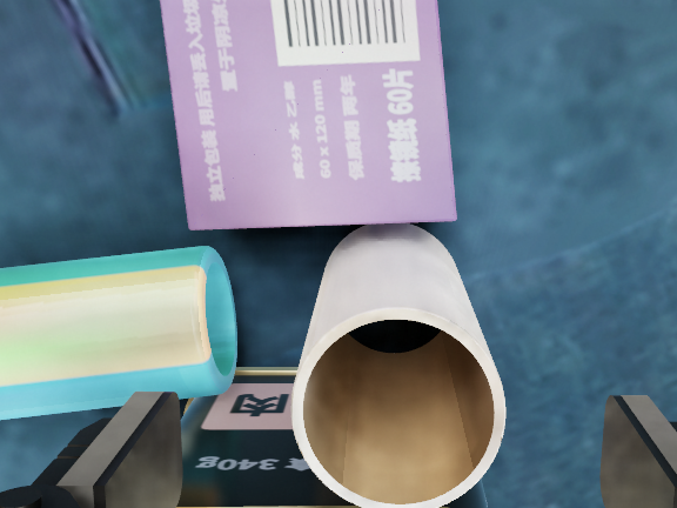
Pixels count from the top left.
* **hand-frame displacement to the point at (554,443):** 5 centimeters right, 6 centimeters down, 11 centimeters forward
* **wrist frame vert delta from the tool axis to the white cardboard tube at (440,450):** 2 centimeters down
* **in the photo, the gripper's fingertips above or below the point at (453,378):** below
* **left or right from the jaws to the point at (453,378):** right
